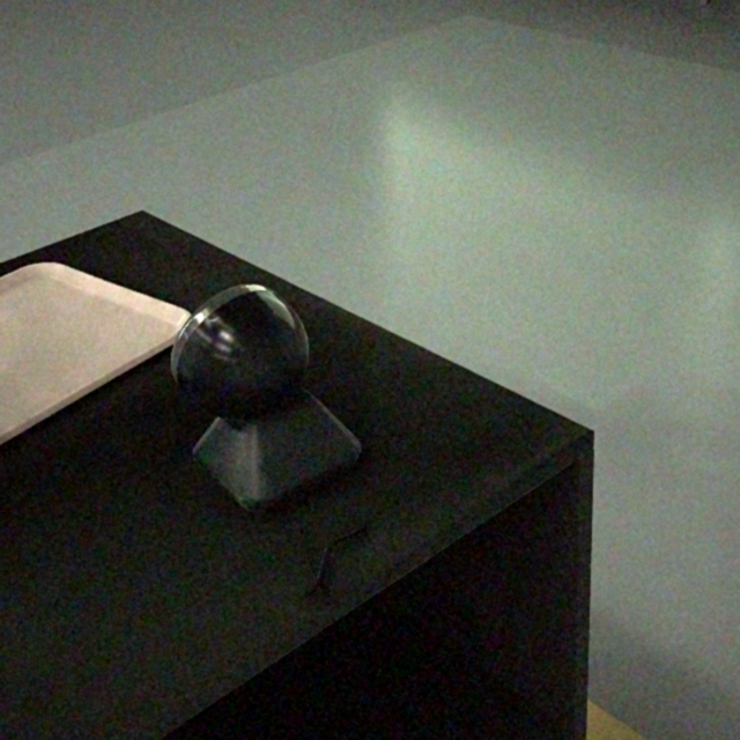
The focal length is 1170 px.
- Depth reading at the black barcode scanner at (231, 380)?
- 77.9 cm
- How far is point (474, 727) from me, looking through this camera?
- 104.4 cm
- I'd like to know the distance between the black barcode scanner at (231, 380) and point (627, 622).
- 122.4 cm
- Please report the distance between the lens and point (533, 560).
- 97.4 cm
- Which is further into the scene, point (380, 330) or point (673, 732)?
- point (673, 732)
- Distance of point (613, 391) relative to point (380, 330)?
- 144.7 cm
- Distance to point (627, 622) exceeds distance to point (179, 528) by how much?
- 101.9 cm
